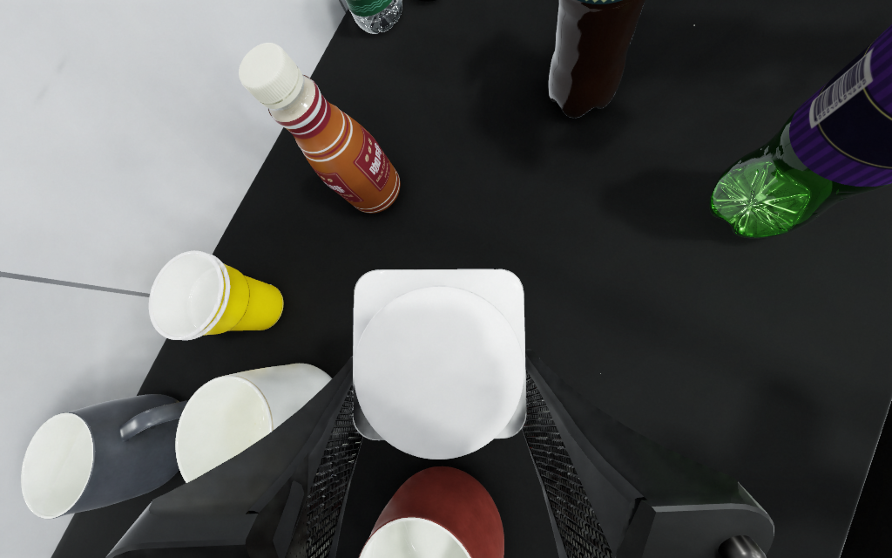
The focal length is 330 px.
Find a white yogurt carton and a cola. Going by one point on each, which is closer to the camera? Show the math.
White yogurt carton: at (420, 353), depth ≈ 7.7 cm
Cola: at (595, 78), depth ≈ 26.8 cm
Compare the depths: 7.7 < 26.8
Closer to the camera: white yogurt carton
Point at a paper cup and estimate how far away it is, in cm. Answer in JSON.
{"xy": [200, 285], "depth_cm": 31.3}
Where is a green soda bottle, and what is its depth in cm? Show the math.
Pixel: (844, 159)
Edge pixels: (794, 111), (865, 192)
Apparent size = √((865 − 794)² + (192 − 111)²) = 108 px
Physical size ≈ 5.6 cm
Depth = focal length × physical size / apparent size = 330 × 5.6 / 108 = 17.1 cm
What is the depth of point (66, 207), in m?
0.265
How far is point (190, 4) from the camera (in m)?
0.284
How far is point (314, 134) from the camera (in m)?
0.235
